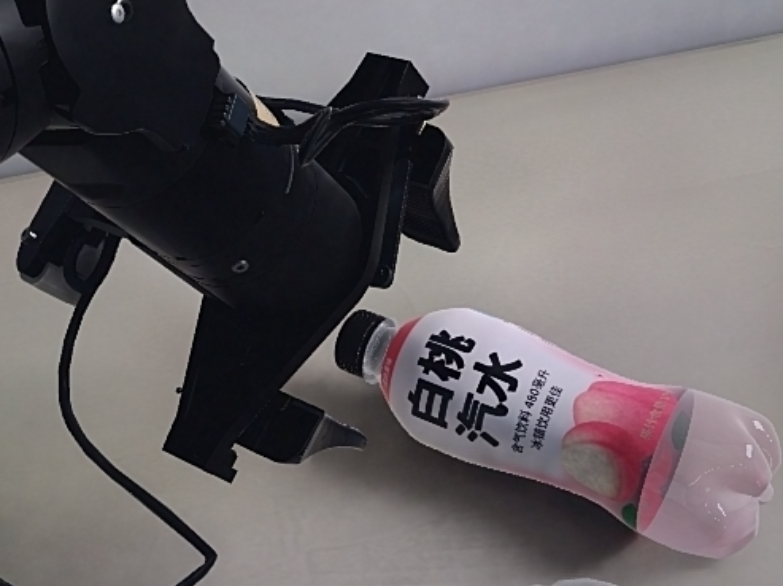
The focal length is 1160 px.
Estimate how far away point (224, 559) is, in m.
0.51
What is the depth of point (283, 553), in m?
0.51
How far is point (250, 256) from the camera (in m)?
0.36
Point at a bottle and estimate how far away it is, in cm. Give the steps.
Position in the image: (574, 426)
Opposite edges: (358, 352), (771, 499)
Size in pixels = √((771 − 358)² + (499 − 352)²) = 438 px
Real size ≈ 19.4 cm
Distance = focal length × real size / size in pixels = 1160 × 19.4 / 438 = 51.4 cm
